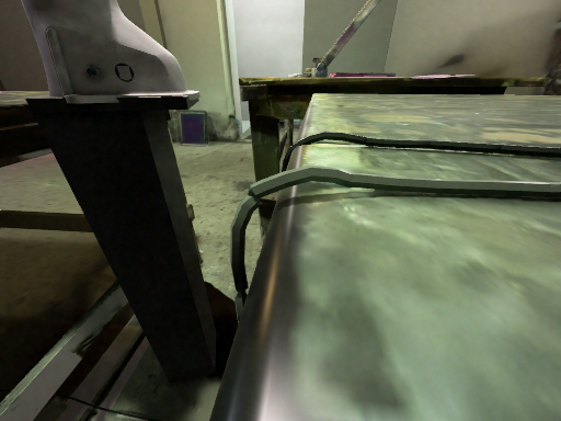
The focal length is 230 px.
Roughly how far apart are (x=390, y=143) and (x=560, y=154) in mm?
85

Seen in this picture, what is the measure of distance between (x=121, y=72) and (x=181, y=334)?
2.019 ft

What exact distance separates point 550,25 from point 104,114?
1.620 metres

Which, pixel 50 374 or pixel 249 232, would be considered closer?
pixel 50 374

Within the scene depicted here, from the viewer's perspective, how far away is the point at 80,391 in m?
0.702

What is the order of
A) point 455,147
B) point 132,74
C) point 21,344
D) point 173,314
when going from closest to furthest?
1. point 455,147
2. point 132,74
3. point 173,314
4. point 21,344

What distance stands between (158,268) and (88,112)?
0.316 meters

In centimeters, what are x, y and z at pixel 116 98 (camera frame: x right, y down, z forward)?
(-23.3, -16.0, 32.0)

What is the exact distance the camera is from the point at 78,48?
0.300 meters

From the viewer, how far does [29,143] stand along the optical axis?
406 millimetres

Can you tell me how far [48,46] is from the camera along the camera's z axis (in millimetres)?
290

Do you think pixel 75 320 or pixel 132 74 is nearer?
pixel 132 74

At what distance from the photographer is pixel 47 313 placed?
3.084ft

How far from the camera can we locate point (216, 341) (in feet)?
2.750

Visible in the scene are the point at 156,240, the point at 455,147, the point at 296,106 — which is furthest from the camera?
the point at 296,106

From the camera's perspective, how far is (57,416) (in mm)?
652

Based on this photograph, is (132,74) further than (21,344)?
No

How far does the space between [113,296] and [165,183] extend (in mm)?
409

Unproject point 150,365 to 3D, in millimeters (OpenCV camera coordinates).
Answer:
(-443, 528, 767)

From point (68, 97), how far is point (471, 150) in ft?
1.469

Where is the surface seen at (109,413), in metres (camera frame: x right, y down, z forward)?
(-0.500, 0.593, 0.656)

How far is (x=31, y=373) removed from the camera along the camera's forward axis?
44.0cm

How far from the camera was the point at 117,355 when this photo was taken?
0.795 m
